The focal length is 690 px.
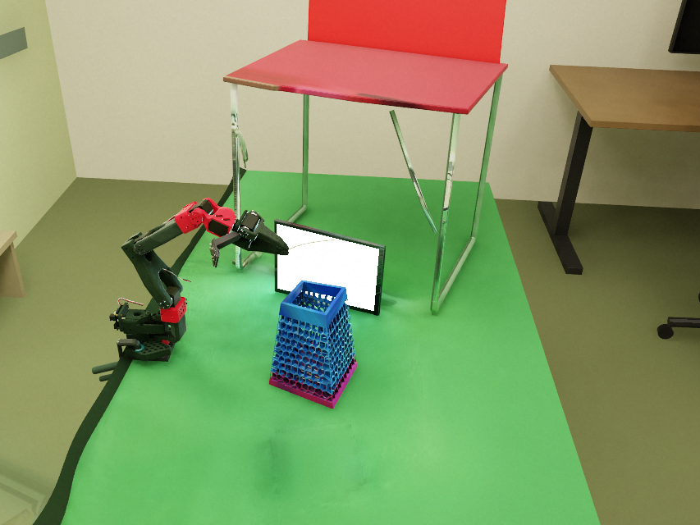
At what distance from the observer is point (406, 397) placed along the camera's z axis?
129.7 centimetres

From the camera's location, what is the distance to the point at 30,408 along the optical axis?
2.251 metres

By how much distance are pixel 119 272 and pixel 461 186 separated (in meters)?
1.605

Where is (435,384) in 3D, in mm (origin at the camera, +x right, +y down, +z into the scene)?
(163, 233, 1332)

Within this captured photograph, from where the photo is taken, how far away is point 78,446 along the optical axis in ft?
3.686

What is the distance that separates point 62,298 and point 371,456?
2014 millimetres

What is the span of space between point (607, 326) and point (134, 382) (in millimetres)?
2067

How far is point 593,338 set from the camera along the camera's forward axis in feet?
8.900

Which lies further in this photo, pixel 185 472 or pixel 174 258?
pixel 174 258

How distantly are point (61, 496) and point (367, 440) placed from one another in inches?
19.52

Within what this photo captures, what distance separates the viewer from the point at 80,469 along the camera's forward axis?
109.7cm

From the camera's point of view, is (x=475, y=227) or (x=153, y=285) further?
(x=475, y=227)

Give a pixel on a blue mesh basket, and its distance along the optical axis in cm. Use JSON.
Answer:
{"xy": [336, 328], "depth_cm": 126.9}

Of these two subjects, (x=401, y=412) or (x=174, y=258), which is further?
(x=174, y=258)

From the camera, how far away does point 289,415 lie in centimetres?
124.3

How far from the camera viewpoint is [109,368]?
1.430m

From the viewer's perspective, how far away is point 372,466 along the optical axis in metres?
1.152

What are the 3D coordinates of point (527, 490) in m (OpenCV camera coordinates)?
(0.286, 0.367, 1.126)
